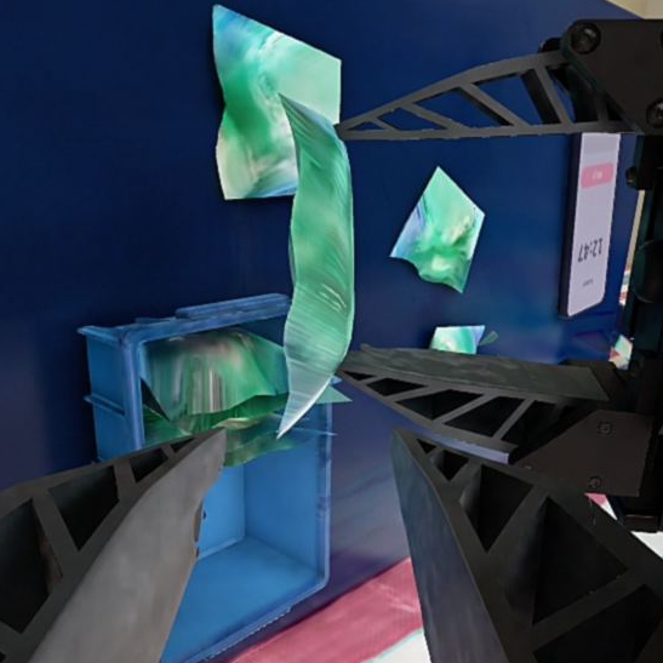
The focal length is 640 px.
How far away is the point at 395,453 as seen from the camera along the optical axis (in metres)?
0.105

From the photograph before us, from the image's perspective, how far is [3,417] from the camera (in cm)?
23.9

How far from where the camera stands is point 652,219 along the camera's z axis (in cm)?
16.5

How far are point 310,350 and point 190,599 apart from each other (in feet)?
0.625

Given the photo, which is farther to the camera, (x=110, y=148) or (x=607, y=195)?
(x=607, y=195)

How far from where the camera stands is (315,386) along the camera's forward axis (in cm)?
15.7

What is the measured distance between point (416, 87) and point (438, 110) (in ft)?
0.076

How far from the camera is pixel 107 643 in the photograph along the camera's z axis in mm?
62

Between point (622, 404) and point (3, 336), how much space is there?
0.207 meters

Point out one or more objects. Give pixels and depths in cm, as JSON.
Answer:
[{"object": "green bag", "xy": [319, 229], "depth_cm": 14.4}, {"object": "phone", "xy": [577, 281], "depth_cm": 51.8}]

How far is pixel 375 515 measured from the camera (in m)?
0.410

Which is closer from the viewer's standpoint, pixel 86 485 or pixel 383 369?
pixel 86 485

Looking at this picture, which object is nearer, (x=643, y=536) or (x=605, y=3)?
(x=605, y=3)

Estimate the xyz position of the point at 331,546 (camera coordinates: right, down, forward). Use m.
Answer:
(0.000, 0.132, 0.388)

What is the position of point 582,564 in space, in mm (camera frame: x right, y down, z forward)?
(26, 24, 65)

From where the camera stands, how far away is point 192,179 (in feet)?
0.892

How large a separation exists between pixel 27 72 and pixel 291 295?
0.490 feet

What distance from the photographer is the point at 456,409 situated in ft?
0.551
